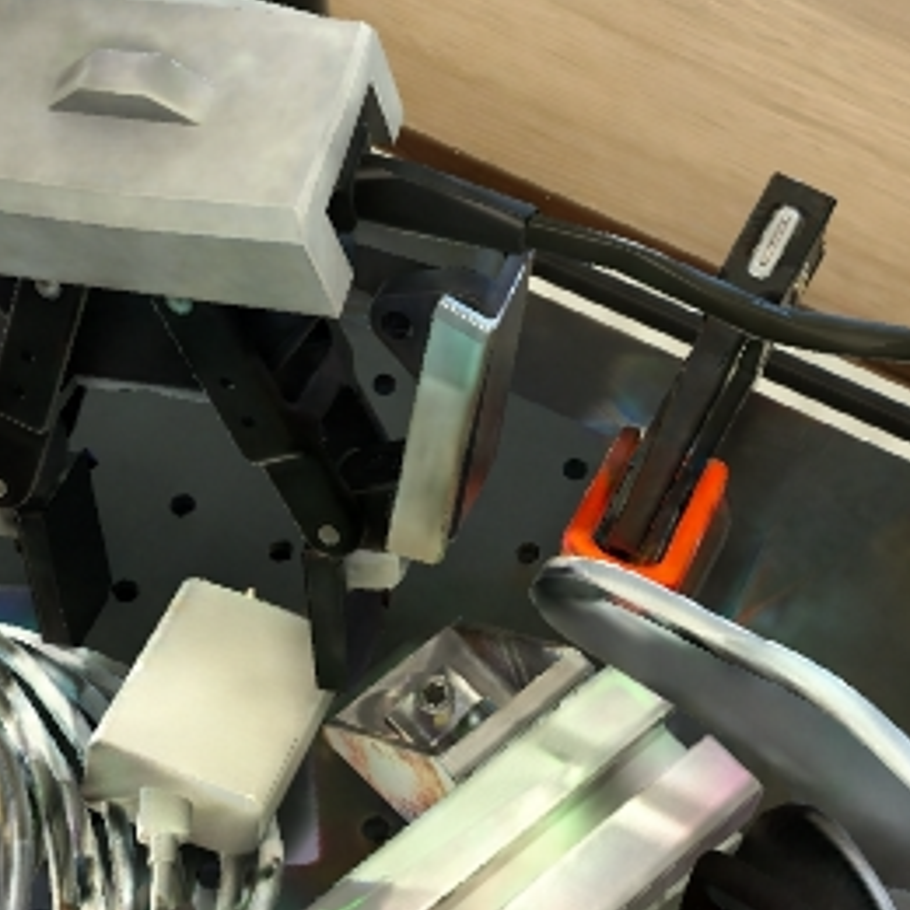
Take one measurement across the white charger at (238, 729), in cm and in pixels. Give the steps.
True size ≈ 3.9 cm
Edge pixels: (129, 674), (300, 760)
Size in the image = √((300 - 129)² + (760 - 674)²) = 191 px
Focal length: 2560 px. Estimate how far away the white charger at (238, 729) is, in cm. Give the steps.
Distance = focal length × true size / size in the image = 2560 × 3.9 / 191 = 52.3 cm
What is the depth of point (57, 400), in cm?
48.5
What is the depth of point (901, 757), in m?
0.42
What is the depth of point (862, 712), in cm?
41.4
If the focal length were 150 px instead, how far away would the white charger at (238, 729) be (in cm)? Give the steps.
Distance = focal length × true size / size in the image = 150 × 3.9 / 191 = 3.1 cm
